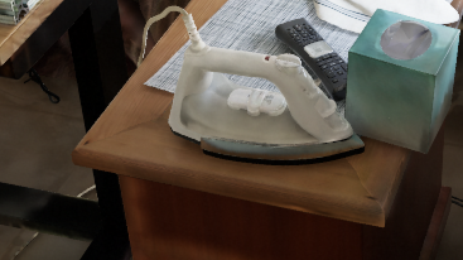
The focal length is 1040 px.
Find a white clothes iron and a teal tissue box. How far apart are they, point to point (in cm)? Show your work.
White clothes iron: pixel (259, 120), depth: about 132.3 cm
Teal tissue box: pixel (414, 58), depth: about 129.2 cm
Difference across the image: about 21.2 cm
Depth difference = 132.3 - 129.2 = 3.1 cm
Straight-line distance = sqrt(difference across the image^2 + depth difference^2) = sqrt(21.2^2 + 3.1^2) = 21.4 cm
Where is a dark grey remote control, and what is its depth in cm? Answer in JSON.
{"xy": [303, 30], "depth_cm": 152.9}
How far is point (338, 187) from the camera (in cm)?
128.6
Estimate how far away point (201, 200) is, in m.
1.390
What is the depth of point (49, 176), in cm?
223.5
